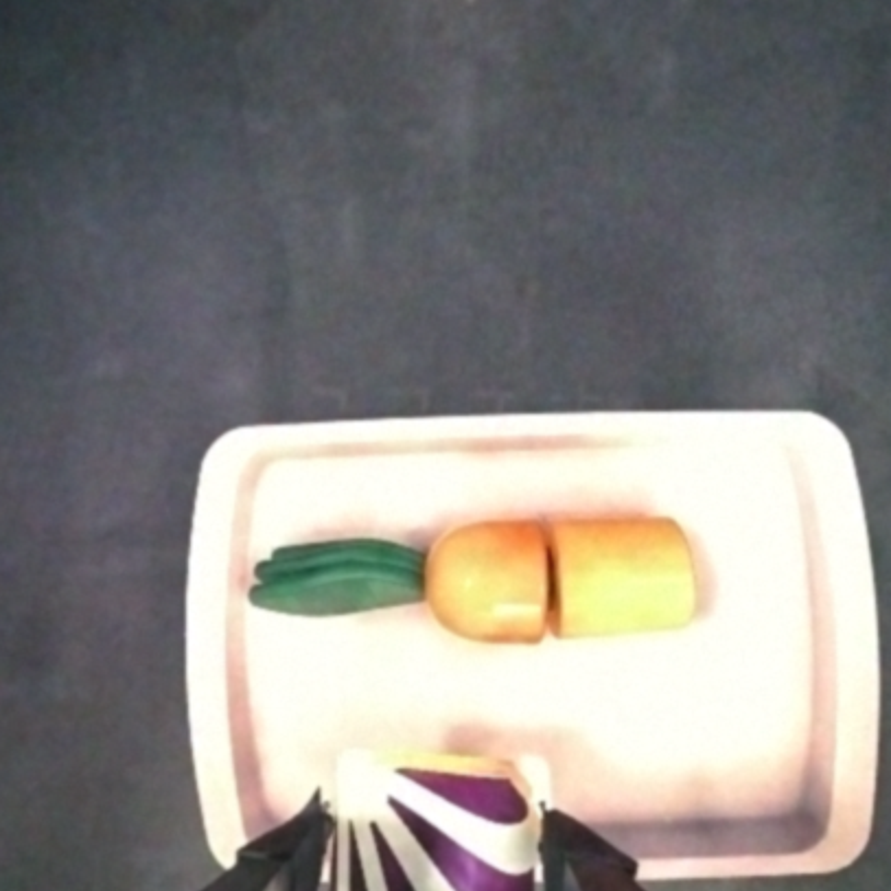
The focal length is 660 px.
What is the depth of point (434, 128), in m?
0.343
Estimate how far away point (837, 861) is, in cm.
20.9
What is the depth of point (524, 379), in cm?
33.8
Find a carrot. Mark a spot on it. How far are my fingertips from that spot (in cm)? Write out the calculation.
Where the fingertips would meet: pixel (435, 830), depth ≈ 17.1 cm
Carrot: pixel (570, 574), depth ≈ 18.7 cm
Forward = object depth - fingertip depth = 18.7 - 17.1 = 1.6 cm
Right of the fingertips ≈ 3.8 cm
Down from the fingertips ≈ -6.2 cm
Distance = √(forward² + right² + down²) = √(1.6² + 3.8² + (-6.2)²) = 7.4 cm
